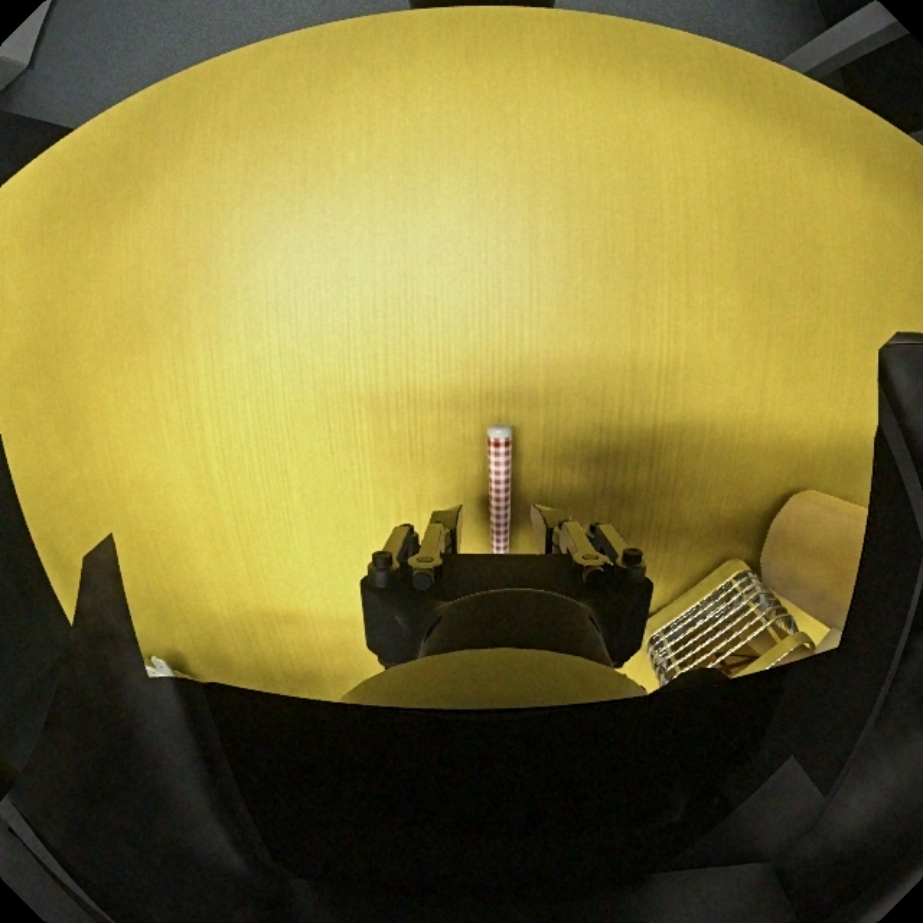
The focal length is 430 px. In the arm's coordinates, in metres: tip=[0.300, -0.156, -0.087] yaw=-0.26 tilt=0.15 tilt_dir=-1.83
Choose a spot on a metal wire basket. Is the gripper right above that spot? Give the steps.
Metal wire basket: at (711, 592)
Spot straight below the gripper: (496, 502)
Offset right in the picture ≈ 0.154 m
Offset up in the picture ≈ -0.069 m
Picture right, in the arm's axes = (cos(yaw), sin(yaw)) = (cos(-0.26), sin(-0.26)) = (0.966, -0.257)
Picture up, in the arm's axes = (-sin(yaw), cos(yaw)) = (0.257, 0.966)
Move = offset right × picture right + offset up × picture up = 0.154 × (0.966, -0.257) + (-0.069) × (0.257, 0.966) = (0.131, -0.106) m
Target = tip + move = (0.300, -0.156) + (0.131, -0.106) = (0.431, -0.262) m
Length of the move = √(0.131² + (-0.106)²) = 0.169 m
Lined up (within 0.02 m)? 0.169 ≥ 0.02, so no
